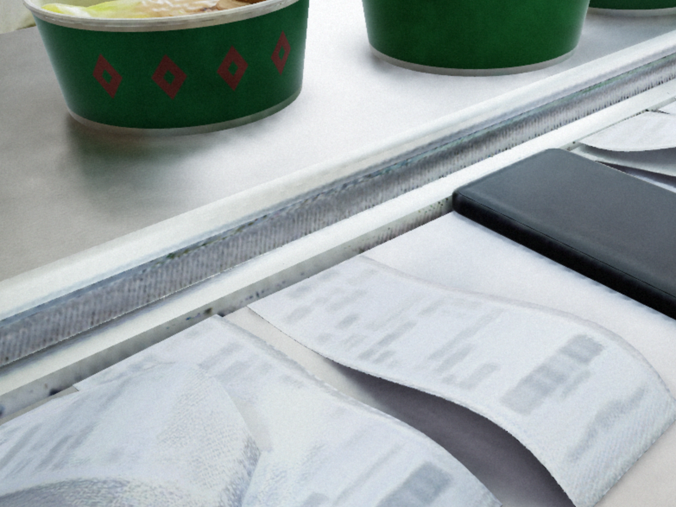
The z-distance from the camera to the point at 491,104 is 44.0 cm.
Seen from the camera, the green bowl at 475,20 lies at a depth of 50.9 cm.
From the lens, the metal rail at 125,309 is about 32.1 cm away.
